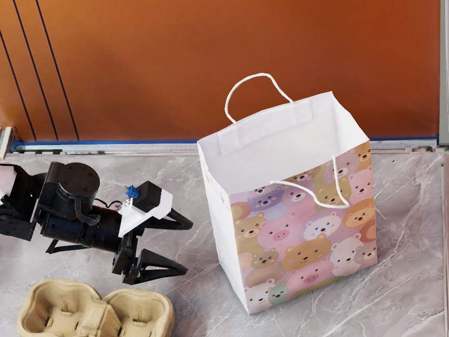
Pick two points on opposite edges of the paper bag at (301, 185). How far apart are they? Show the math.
Actual span ≈ 23.3 cm
Edges: (208, 203), (372, 173)
Span in pixels = √((372 − 208)² + (203 − 173)²) = 167 px
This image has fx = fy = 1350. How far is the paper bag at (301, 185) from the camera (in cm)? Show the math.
Depth = focal length × actual span ÷ span in pixels = 1350 × 23.3 ÷ 167 = 188.4 cm
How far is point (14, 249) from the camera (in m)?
2.08
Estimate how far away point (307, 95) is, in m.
2.16
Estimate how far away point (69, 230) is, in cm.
187.9
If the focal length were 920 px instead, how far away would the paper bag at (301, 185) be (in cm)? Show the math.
Depth = focal length × actual span ÷ span in pixels = 920 × 23.3 ÷ 167 = 128.4 cm
